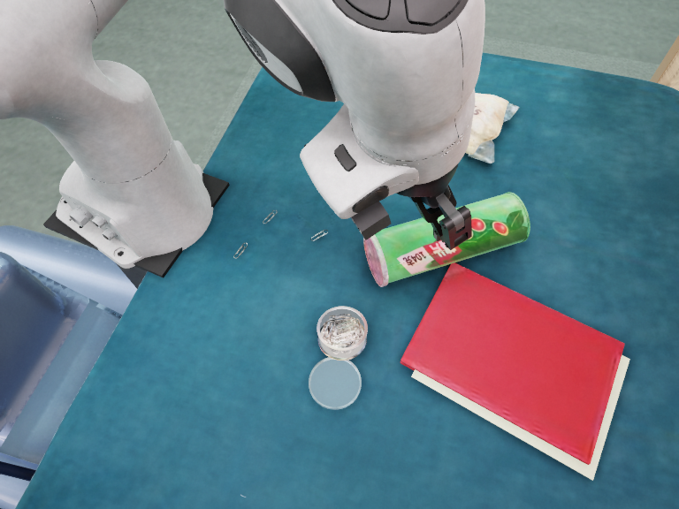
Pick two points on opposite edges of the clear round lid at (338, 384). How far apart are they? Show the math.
True size ≈ 6.1 cm
Opposite edges: (308, 380), (360, 387)
Apparent size = sqrt((360 - 308)^2 + (387 - 380)^2) = 52 px
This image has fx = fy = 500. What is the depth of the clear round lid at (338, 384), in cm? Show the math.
Depth = focal length * true size / apparent size = 500 * 6.1 / 52 = 58.7 cm
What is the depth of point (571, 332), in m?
0.595
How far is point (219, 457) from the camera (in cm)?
54.3
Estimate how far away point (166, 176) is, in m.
0.593
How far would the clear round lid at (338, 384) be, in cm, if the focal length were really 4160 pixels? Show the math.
Depth = focal length * true size / apparent size = 4160 * 6.1 / 52 = 488.0 cm
